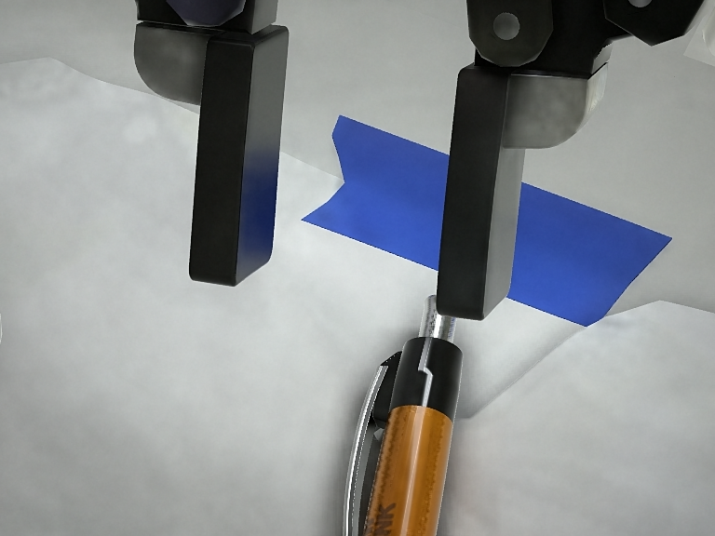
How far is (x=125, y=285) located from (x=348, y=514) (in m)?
0.07

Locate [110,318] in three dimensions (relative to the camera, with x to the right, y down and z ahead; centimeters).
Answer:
(-4.5, 0.9, 56.0)

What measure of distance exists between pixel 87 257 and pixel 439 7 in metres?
0.09

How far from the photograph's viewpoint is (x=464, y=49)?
1.934ft

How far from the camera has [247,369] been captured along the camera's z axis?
0.55 meters

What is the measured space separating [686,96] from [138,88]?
10.3 centimetres

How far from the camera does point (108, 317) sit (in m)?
0.56

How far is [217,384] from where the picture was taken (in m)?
0.55

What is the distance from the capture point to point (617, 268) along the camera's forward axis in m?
0.56

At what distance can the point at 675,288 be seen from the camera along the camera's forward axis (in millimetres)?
560

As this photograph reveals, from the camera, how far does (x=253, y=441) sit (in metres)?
0.55

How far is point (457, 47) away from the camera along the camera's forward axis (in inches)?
23.22

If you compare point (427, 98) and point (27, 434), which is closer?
point (27, 434)

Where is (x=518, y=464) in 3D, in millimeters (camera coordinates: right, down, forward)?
(28, 34, 535)

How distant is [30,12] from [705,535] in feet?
0.56

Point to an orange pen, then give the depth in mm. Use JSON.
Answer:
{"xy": [424, 441], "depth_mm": 530}

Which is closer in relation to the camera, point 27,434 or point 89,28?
point 27,434

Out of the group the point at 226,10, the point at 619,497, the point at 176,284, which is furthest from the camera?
the point at 176,284
